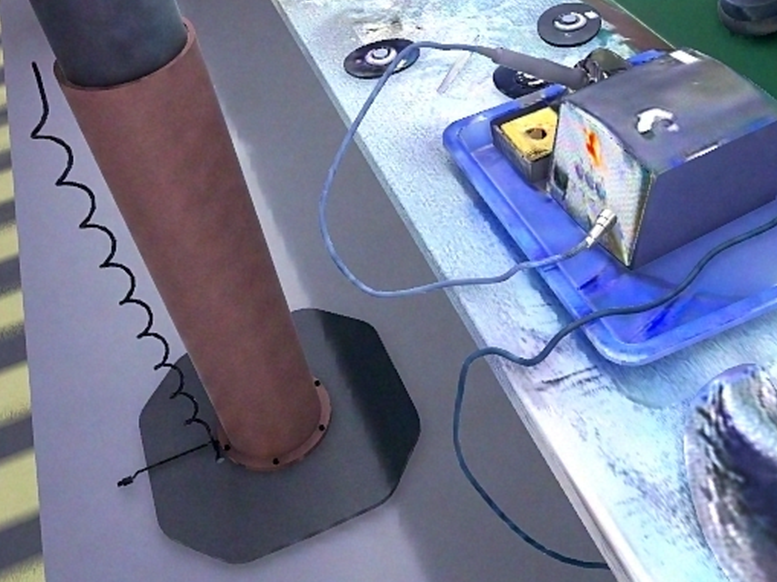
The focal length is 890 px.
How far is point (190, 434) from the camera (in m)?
1.62
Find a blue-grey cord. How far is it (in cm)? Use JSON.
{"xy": [408, 49], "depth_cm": 80.3}
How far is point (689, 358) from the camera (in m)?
0.72
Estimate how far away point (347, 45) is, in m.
1.16
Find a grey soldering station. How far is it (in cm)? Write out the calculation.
Location: (629, 151)
Opposite edges: (558, 203), (772, 96)
Size in pixels = √((772 - 558)² + (203 - 96)²) = 239 px
True size ≈ 20.9 cm
Distance = focal length · true size / size in pixels = 890 · 20.9 / 239 = 77.8 cm
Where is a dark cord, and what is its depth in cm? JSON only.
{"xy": [571, 329], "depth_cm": 71.6}
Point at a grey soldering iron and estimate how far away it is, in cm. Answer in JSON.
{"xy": [535, 67], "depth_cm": 84.2}
